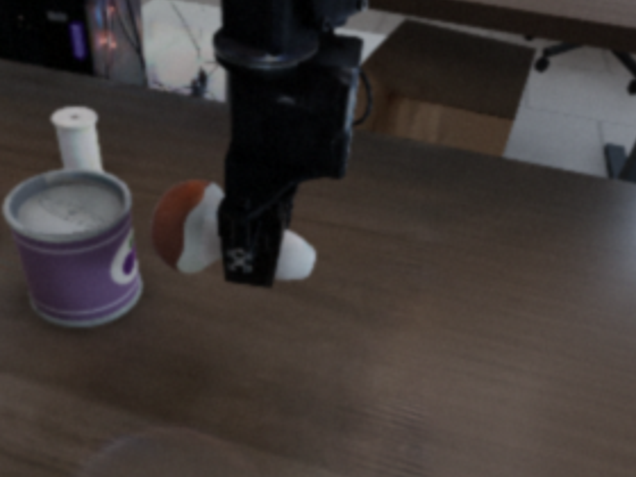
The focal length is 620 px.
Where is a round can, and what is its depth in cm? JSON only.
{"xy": [103, 280], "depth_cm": 32.6}
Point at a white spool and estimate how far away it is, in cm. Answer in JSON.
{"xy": [78, 139], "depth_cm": 41.4}
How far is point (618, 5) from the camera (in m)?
0.409
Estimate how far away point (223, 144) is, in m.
0.499
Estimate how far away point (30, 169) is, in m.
0.454
